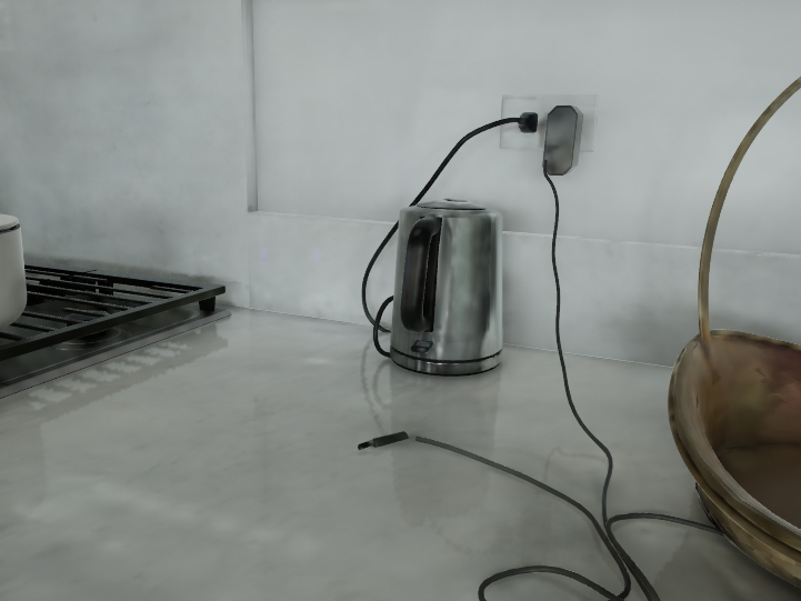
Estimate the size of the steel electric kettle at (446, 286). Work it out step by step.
Physical size ≈ 18.8 cm
Edge pixels: (446, 198), (446, 362)
Size in pixels = 362 − 198 = 164 px
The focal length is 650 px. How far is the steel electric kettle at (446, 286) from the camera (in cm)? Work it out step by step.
Depth = focal length × physical size ÷ size in pixels = 650 × 18.8 ÷ 164 = 74.5 cm
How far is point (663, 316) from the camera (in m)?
0.79
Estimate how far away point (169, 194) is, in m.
1.02
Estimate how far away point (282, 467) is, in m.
0.52
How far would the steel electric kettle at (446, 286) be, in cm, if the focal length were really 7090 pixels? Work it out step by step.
Depth = focal length × physical size ÷ size in pixels = 7090 × 18.8 ÷ 164 = 812.8 cm
